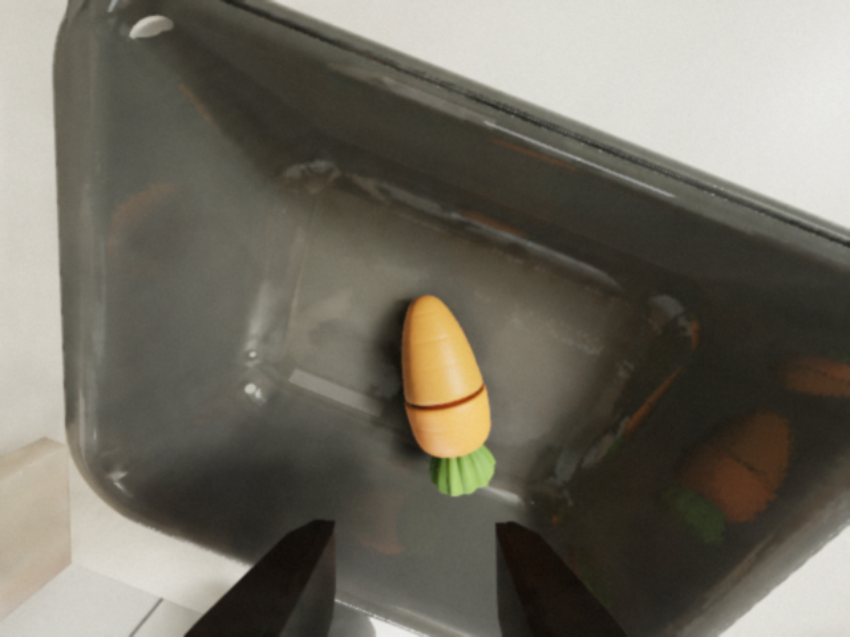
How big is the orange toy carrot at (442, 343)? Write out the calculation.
Real size: about 4.5 cm
Edge pixels: (442, 301), (442, 407)
Apparent size = 407 - 301 = 106 px
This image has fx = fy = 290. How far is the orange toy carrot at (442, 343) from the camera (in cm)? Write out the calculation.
Distance = focal length * real size / apparent size = 290 * 4.5 / 106 = 12.3 cm
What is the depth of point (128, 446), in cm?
11.5
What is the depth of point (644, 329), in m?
0.134
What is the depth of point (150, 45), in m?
0.074
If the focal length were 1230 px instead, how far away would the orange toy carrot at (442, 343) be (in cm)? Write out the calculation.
Distance = focal length * real size / apparent size = 1230 * 4.5 / 106 = 52.2 cm
